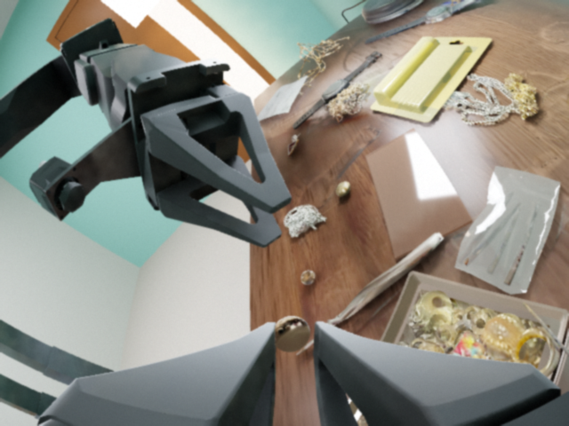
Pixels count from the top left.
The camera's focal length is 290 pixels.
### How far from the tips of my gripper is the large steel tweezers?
The fingertips are 86 mm from the large steel tweezers.

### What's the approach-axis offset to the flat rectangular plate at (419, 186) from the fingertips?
Estimated 103 mm.

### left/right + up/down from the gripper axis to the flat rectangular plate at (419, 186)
Aligning the claw with the flat rectangular plate at (419, 186) in the tool frame takes 92 mm to the right and 50 mm up.

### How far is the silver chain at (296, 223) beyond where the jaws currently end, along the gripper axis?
Estimated 172 mm.

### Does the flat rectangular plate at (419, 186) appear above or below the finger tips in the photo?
In the photo, the flat rectangular plate at (419, 186) is above the finger tips.

